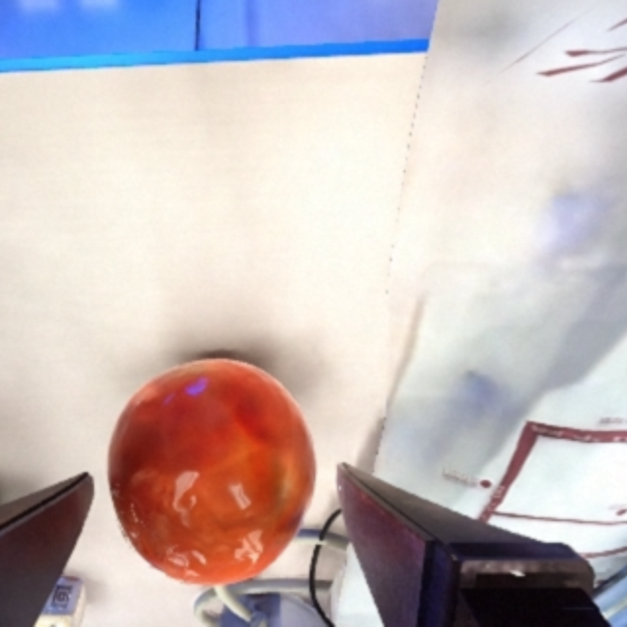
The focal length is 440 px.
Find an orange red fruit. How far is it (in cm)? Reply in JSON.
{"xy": [216, 522], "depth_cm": 13.1}
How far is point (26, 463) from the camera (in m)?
0.234
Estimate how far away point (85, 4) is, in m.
0.728
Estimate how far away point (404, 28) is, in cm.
74.4
